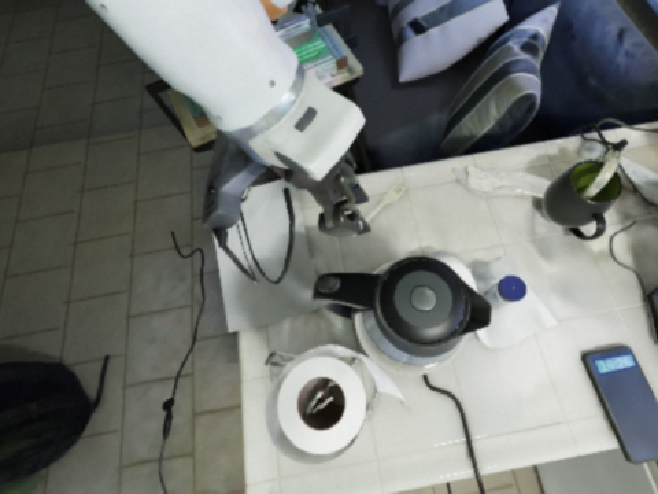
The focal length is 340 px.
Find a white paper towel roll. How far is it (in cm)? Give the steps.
Pixel: (281, 412)
Edges: (272, 441), (374, 362)
Apparent size = √((374 - 272)² + (441 - 362)²) = 129 px
Real size ≈ 11.5 cm
Distance = focal length × real size / apparent size = 340 × 11.5 / 129 = 30.3 cm
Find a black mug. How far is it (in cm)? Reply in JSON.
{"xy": [570, 202], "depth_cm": 56.6}
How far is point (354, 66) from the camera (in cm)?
108.8
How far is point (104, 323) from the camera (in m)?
1.565
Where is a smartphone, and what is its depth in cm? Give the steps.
Pixel: (606, 367)
Edges: (606, 417), (653, 393)
Apparent size = √((653 - 606)² + (417 - 393)²) = 53 px
Real size ≈ 8.5 cm
Distance = focal length × real size / apparent size = 340 × 8.5 / 53 = 54.5 cm
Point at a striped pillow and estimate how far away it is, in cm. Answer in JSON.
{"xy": [507, 76], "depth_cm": 94.4}
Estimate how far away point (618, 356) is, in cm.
55.0
